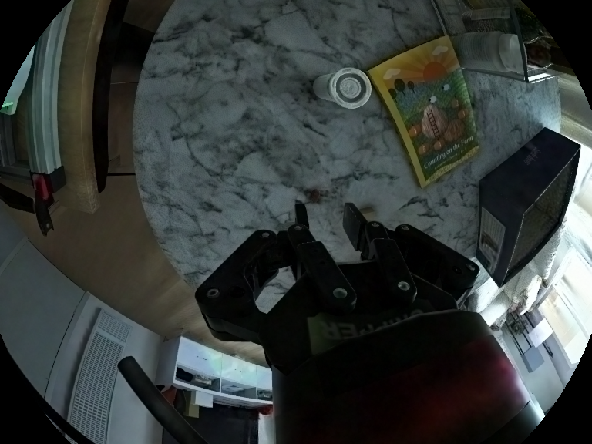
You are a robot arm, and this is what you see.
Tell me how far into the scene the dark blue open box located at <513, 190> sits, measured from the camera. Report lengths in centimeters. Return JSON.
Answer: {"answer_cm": 23.8}
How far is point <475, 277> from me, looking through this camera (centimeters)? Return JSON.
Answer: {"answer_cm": 7.8}
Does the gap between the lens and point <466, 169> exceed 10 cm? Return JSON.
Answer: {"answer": true}
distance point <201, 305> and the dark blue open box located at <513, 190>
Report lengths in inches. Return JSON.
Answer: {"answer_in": 17.8}
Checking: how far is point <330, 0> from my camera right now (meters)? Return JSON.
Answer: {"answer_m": 0.148}
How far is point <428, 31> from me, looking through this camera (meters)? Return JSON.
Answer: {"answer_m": 0.165}
